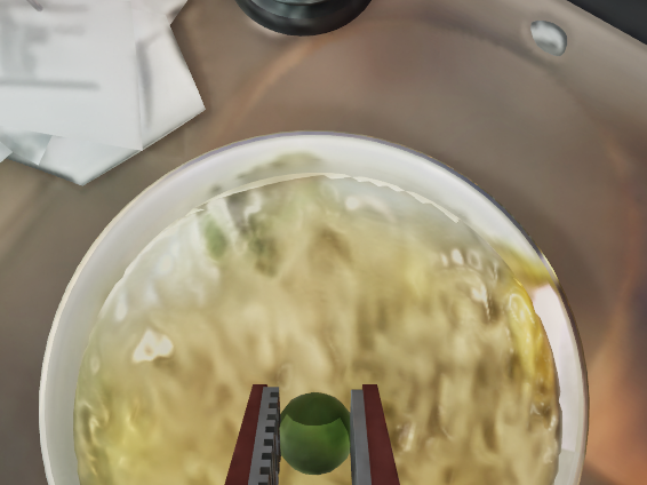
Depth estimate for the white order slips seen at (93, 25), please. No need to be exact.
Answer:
roughly 27 cm
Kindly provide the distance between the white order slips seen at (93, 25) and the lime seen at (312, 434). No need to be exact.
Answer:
roughly 24 cm
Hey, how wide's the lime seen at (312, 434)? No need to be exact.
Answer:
roughly 2 cm
